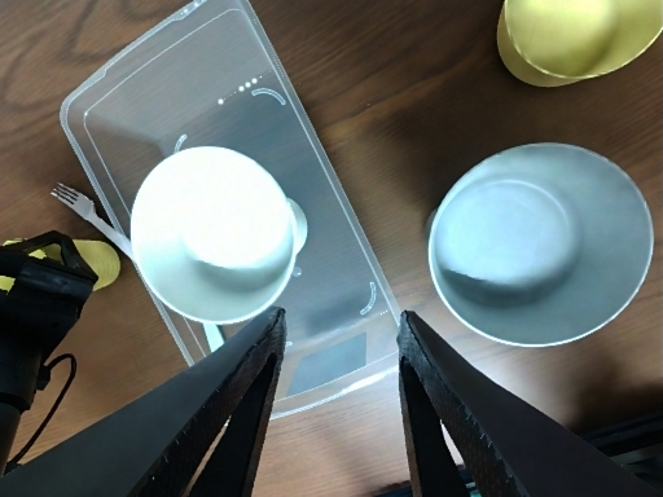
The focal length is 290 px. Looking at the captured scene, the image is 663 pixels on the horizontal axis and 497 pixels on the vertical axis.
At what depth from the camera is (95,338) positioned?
0.380 meters

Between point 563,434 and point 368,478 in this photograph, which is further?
point 368,478

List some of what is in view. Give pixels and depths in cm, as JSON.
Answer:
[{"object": "grey bowl", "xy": [580, 227], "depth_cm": 19.5}, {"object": "white fork", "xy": [79, 205], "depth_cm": 35.4}, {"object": "white bowl", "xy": [228, 210], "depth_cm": 23.4}]

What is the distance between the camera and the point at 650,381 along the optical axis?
0.289 metres

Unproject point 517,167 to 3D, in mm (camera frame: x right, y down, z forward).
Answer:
(123, -53, 189)

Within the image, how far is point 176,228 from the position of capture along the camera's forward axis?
0.231 metres

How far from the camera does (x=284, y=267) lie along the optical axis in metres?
0.230

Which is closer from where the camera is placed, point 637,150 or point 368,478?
point 637,150

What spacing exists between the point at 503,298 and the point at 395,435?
0.226 meters

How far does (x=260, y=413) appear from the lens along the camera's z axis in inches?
3.01

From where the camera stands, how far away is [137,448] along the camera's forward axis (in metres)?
0.037

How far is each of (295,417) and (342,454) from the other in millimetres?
72

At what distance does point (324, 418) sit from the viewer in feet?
1.137

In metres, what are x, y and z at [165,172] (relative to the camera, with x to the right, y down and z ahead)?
(-0.114, -0.052, 0.196)

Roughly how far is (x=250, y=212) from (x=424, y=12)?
258 millimetres

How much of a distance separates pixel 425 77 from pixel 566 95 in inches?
5.17

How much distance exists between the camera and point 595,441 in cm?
29.2
